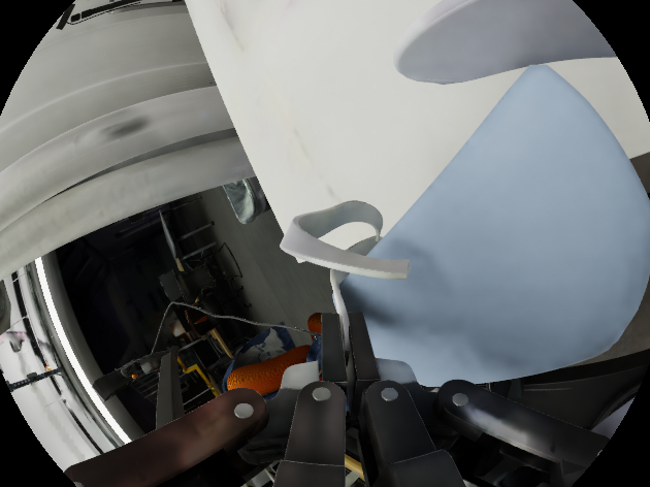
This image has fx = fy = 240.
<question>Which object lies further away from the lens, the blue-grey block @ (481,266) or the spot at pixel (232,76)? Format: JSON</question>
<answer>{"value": "spot at pixel (232,76)"}</answer>
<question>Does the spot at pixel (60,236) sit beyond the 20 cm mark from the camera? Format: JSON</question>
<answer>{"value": true}</answer>
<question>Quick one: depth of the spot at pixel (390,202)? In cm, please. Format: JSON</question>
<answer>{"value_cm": 26.8}</answer>
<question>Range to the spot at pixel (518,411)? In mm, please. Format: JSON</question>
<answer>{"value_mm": 35}</answer>
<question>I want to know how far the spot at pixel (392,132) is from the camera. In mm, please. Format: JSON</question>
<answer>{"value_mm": 227}</answer>
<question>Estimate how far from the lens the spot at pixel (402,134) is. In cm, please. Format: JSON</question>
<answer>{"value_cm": 22.0}</answer>
